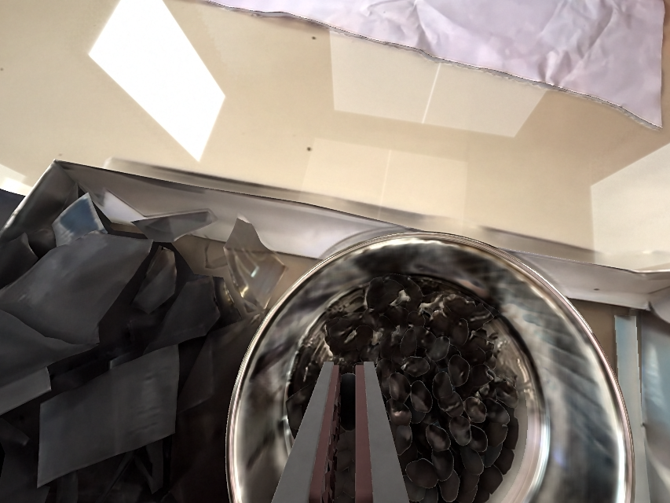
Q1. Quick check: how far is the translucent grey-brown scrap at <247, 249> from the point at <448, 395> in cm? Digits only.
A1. 16.9

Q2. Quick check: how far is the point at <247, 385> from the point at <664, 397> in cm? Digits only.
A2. 26.4

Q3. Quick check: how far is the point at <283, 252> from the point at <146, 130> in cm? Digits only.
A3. 18.2

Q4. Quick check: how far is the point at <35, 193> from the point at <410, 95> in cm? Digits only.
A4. 30.4

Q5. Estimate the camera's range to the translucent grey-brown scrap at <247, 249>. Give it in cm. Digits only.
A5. 21.9

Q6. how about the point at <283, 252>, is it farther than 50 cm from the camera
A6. no

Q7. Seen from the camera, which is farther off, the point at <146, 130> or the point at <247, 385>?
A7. point at <146, 130>

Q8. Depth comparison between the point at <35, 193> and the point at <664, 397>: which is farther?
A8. point at <35, 193>

